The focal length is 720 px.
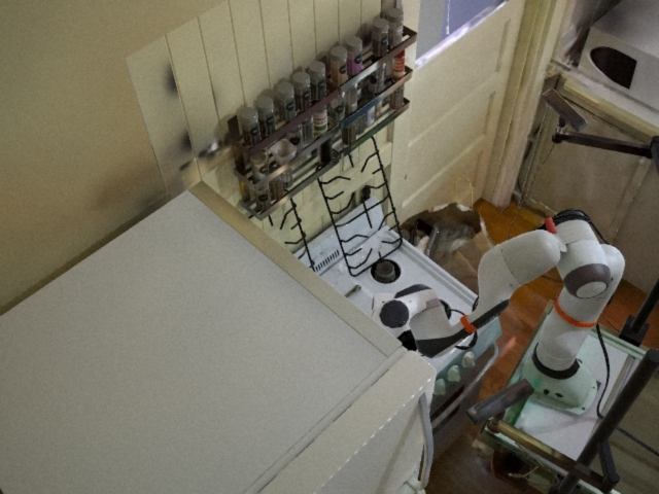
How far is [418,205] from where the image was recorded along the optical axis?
10.537ft

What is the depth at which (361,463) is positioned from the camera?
136.0 centimetres

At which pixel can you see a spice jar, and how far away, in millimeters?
[253,131], 1729 millimeters

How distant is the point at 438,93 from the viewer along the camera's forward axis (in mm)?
2751

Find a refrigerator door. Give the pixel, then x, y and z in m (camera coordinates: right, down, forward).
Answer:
(377, 464), at (0.097, 0.441, 1.451)

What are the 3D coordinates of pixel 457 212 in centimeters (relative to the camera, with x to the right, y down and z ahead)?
(48.3, -13.0, 270.3)

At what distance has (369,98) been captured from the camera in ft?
6.808

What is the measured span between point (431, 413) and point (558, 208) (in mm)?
1540

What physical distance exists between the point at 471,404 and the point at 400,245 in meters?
0.729

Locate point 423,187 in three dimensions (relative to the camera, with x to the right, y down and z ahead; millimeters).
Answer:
(415, -261, 3154)

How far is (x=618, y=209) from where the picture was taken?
10.513 ft

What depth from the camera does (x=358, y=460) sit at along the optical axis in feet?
4.369

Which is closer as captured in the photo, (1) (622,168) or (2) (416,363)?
(2) (416,363)

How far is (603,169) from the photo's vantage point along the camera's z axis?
3140mm

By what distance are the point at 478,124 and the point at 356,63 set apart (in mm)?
1461

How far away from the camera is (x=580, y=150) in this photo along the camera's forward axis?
317.6cm

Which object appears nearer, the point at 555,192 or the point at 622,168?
the point at 622,168

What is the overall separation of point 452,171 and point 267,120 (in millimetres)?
1692
